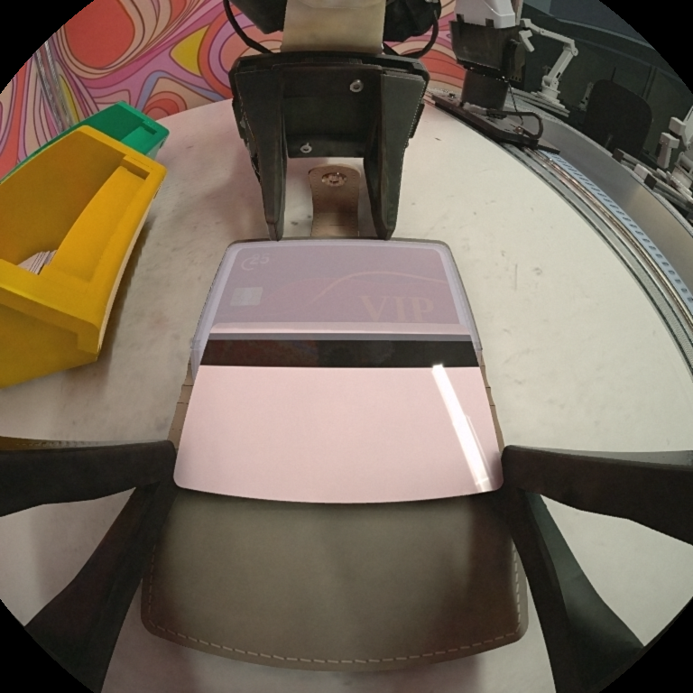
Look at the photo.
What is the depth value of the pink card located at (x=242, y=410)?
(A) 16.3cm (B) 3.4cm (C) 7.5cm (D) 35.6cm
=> C
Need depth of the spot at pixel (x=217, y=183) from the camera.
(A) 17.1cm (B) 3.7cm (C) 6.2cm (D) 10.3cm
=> A
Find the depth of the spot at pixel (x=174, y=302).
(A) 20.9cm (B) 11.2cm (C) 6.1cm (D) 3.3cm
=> B
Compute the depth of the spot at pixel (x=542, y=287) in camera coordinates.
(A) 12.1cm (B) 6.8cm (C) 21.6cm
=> A
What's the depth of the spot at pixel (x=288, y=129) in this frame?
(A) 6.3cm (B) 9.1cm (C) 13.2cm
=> C
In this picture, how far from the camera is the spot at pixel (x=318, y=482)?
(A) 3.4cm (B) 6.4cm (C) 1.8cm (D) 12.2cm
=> B
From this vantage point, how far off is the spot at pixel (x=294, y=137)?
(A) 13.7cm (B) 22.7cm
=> A
